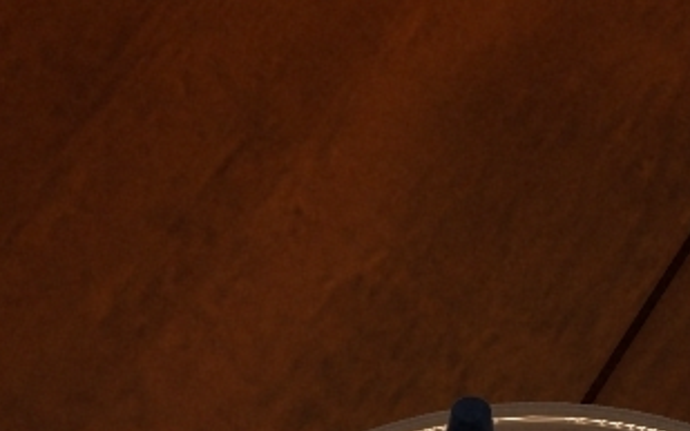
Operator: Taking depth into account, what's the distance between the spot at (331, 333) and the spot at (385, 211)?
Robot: about 2.3 cm
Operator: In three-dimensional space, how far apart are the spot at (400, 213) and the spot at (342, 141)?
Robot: about 1.7 cm
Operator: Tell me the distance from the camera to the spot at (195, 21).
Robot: about 30.3 cm
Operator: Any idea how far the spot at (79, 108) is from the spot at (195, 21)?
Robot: about 2.6 cm
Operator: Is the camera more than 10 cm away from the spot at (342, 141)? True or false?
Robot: true
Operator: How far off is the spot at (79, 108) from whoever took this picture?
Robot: about 29.9 cm
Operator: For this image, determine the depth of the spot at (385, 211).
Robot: about 28.7 cm
